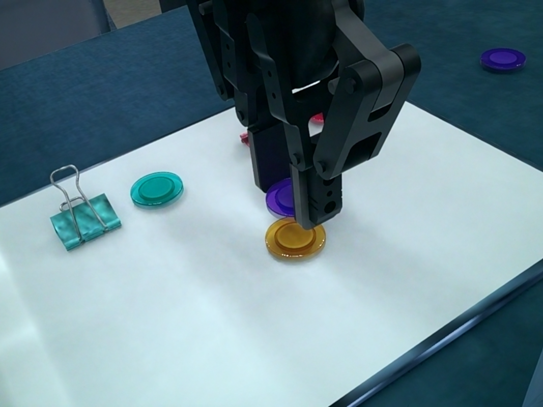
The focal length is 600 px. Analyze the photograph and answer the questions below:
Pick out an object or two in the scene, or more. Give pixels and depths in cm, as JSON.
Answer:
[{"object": "teal disc", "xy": [142, 191], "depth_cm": 33.9}, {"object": "teal binder clip", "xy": [98, 217], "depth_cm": 32.1}, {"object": "purple disc", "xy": [513, 57], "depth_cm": 42.7}]

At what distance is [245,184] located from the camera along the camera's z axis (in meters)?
0.347

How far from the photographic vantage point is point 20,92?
1.571 feet

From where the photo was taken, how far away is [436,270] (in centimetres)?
28.2

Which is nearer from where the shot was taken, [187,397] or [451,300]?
[187,397]

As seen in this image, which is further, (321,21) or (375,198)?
(375,198)

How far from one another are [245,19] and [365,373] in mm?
150

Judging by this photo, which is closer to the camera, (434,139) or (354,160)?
(354,160)

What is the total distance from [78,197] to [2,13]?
411 mm

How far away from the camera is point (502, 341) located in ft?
0.838

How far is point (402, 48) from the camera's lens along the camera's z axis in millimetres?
197

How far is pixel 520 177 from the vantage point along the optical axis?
327 mm

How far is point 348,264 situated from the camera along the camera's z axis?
0.952ft

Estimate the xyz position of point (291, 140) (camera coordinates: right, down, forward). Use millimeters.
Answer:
(8, -26, 248)

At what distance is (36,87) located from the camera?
0.484m

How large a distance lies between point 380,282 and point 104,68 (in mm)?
326

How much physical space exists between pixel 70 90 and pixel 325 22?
0.328m

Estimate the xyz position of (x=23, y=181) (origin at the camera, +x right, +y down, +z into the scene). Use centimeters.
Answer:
(-15.9, -1.4, 38.2)
